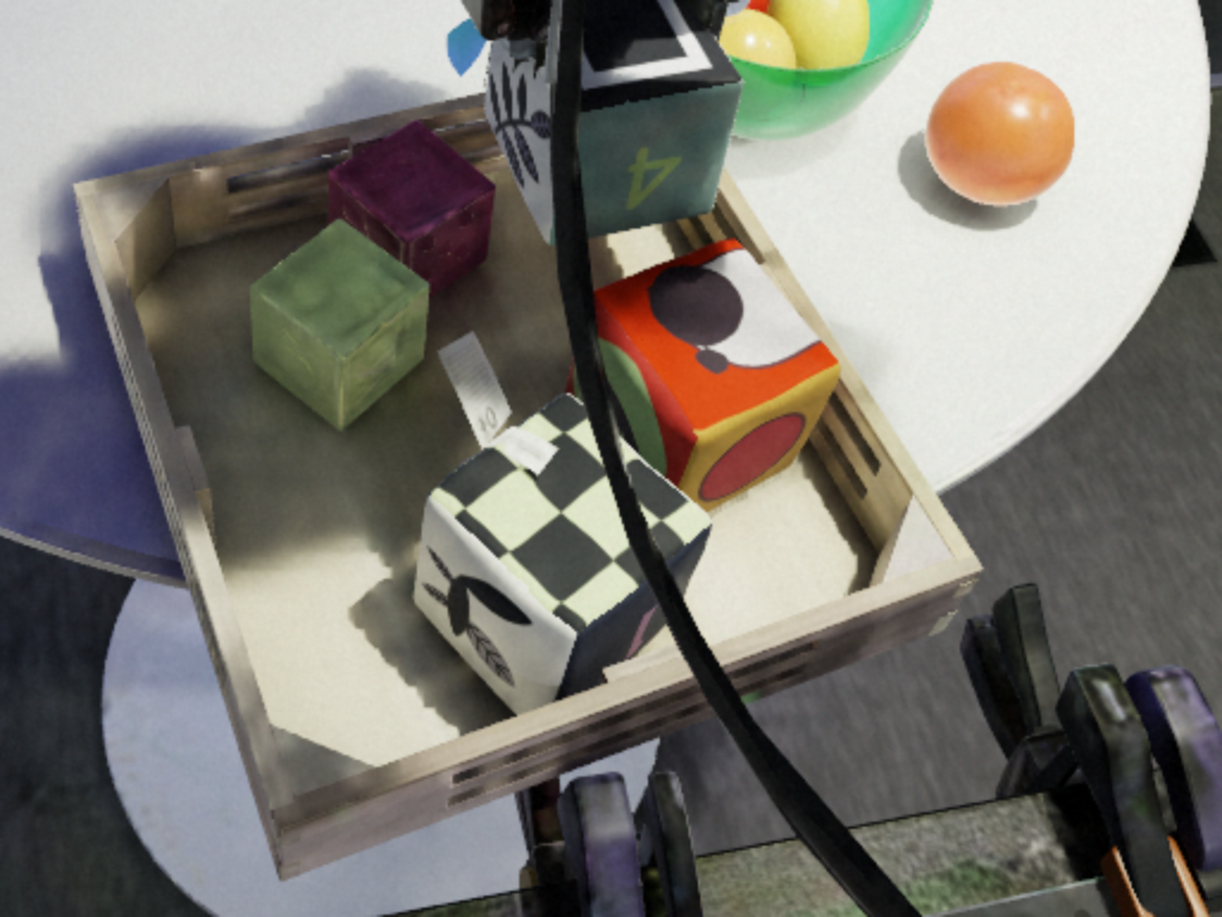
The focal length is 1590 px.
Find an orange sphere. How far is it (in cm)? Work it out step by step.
Pixel: (994, 132)
Edges: (924, 133), (1074, 133)
Size in the image = 1074 − 924 = 150 px
Real size ≈ 7.1 cm
Depth = focal length × real size ÷ size in the image = 1590 × 7.1 ÷ 150 = 75.3 cm
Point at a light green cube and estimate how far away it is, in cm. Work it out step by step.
Pixel: (358, 344)
Edges: (286, 386), (391, 255)
Size in the image = √((391 − 286)² + (386 − 255)²) = 168 px
Real size ≈ 7.5 cm
Depth = focal length × real size ÷ size in the image = 1590 × 7.5 ÷ 168 = 71.0 cm
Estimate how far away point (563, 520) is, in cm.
57.3
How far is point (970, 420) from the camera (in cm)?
72.4
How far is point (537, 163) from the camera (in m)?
0.65
